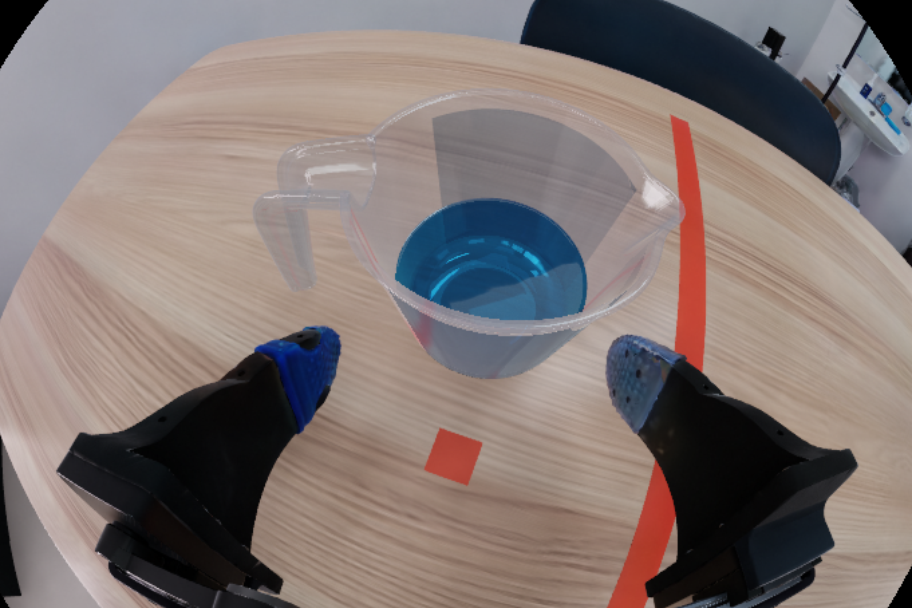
- Estimate the distance between the fingertips and the spot at 658,106. In inches, please.
- 12.3 inches
- Estimate the distance between the fingertips and the spot at 715,318. In inches, please.
- 6.0 inches
- Estimate the distance between the fingertips and the spot at 354,403. In inches, please.
- 2.8 inches
